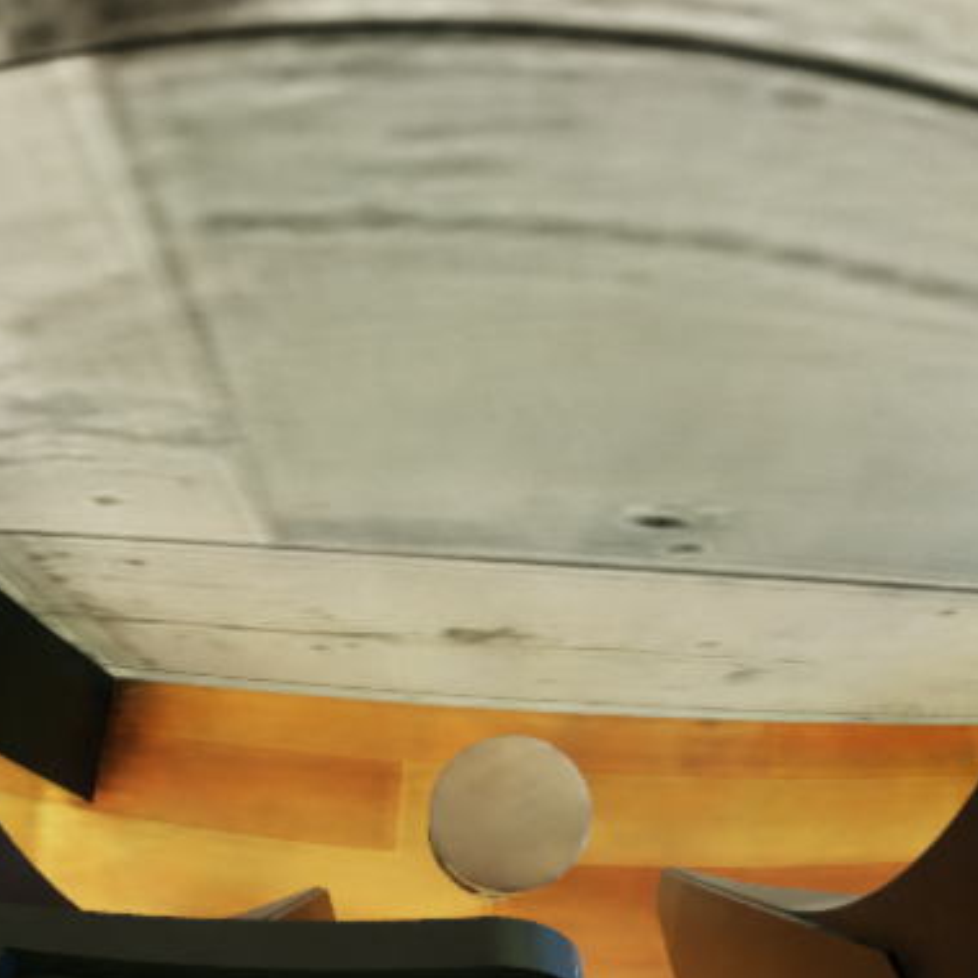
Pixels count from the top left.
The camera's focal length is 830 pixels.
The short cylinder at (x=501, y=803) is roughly 2.8 cm across.
